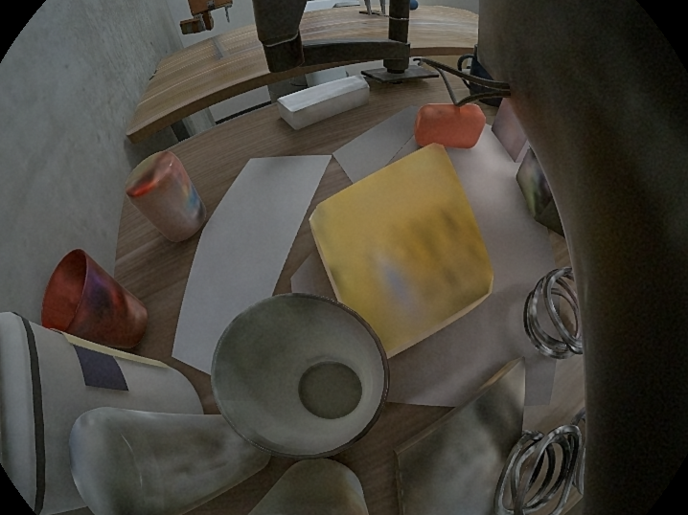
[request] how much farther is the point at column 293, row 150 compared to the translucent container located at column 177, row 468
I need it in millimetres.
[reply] 287 mm
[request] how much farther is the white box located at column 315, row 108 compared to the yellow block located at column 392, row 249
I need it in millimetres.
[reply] 158 mm
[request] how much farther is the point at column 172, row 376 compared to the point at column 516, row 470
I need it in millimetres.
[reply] 70 mm
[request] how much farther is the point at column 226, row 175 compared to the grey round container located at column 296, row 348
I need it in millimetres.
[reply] 182 mm
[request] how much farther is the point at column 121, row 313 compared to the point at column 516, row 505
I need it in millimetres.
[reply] 96 mm
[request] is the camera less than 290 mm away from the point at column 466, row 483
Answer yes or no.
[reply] Yes
